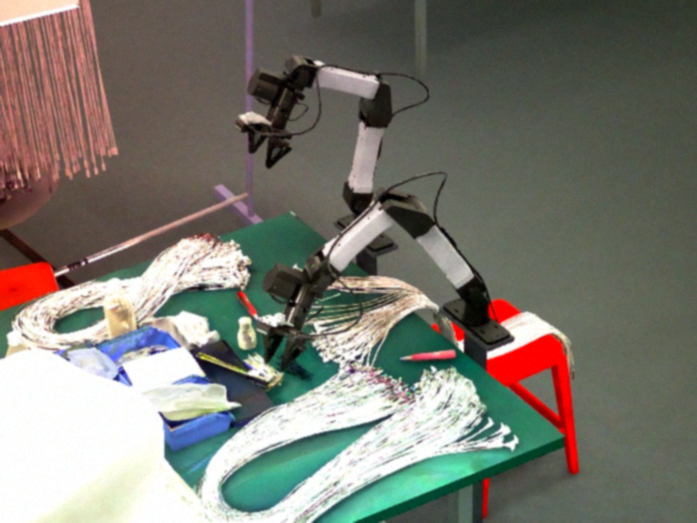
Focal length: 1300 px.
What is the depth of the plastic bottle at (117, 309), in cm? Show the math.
True span ≈ 10.9 cm
Opposite edges: (114, 292), (123, 334)
Apparent span = √((123 − 114)² + (334 − 292)²) = 43 px
Depth = focal length × true span / apparent span = 1300 × 10.9 / 43 = 329.5 cm
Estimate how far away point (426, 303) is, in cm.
335.6
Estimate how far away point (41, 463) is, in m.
2.216
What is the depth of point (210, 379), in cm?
303.2
